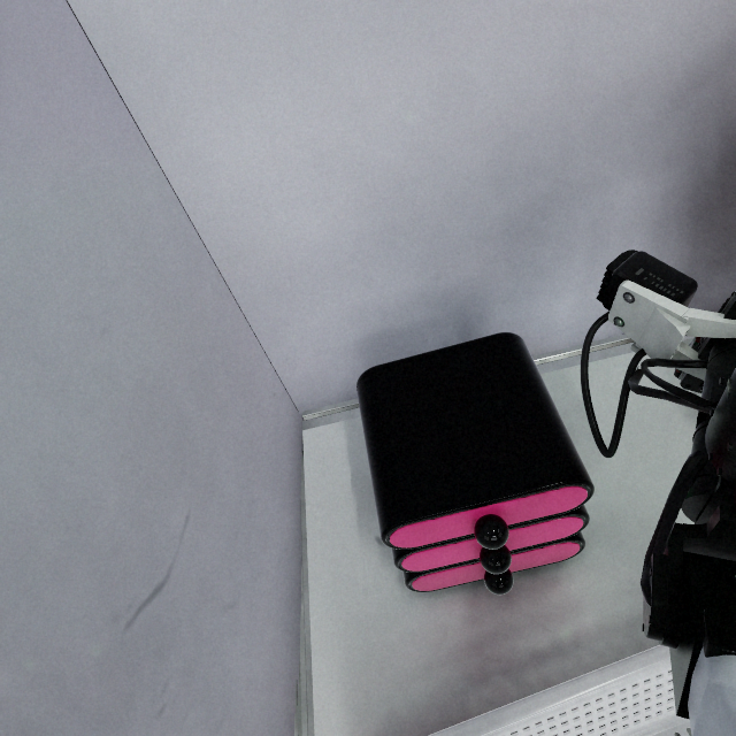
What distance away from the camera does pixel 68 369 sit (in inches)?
13.86

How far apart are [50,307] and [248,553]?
0.332 metres

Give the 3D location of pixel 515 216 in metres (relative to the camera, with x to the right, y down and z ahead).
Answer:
(0.174, -0.178, 0.637)

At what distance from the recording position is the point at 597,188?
0.621 metres

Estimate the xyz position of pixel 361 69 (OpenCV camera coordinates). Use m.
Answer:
(-0.006, -0.275, 0.500)

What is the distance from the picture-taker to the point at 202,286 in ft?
1.935

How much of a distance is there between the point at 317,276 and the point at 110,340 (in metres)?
0.308

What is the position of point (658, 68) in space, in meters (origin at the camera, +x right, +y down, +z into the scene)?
(0.284, -0.293, 0.530)

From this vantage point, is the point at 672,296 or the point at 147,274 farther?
the point at 147,274

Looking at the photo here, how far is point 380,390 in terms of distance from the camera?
1.914ft

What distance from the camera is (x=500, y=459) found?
49.7cm

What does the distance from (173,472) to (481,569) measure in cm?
34.0

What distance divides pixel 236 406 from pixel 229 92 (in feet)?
1.049

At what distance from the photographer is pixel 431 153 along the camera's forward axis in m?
0.568

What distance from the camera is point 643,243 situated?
68.8 cm

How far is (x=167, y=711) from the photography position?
1.254 ft

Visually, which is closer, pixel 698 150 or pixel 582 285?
pixel 698 150

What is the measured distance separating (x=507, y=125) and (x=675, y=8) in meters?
0.169

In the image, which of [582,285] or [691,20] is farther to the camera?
[582,285]

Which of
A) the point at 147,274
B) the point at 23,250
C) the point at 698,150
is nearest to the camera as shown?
the point at 23,250

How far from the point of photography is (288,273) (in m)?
0.659

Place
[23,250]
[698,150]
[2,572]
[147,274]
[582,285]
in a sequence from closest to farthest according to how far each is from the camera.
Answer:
[2,572]
[23,250]
[147,274]
[698,150]
[582,285]

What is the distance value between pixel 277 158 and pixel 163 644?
447mm
